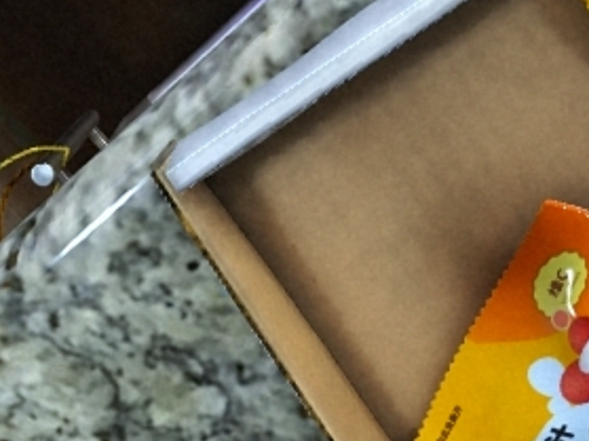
Check the photo: how much farther is the surface at <112, 9> than the surface at <144, 435>? (in centimetres) Format: JSON
Answer:
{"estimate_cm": 80.0}
Along the viewing direction, how far away is the surface at <245, 49>? (in centimetres) Format: JSON
Answer:
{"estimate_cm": 27.6}
What's the depth to the surface at <193, 262>? (in centimetres) Format: JSON
Answer:
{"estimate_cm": 28.5}
From where this photo was taken, how far away is the surface at <110, 408>? (in centimetres) Format: JSON
Answer:
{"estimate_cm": 29.4}
dist the surface at <144, 435> to the surface at <271, 416>? (in centimetres) Format: JSON
Answer:
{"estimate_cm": 3.8}
Quick one: depth of the surface at <62, 378>? (in centimetres) Format: JSON
Answer:
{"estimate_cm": 29.1}
Range to the surface at <271, 416>? (in centimetres) Format: JSON
Answer:
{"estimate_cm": 29.8}
Find the distance between the surface at <193, 262> and the surface at <110, 408>. (in centimetres) Format: JSON
Answer:
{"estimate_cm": 5.1}
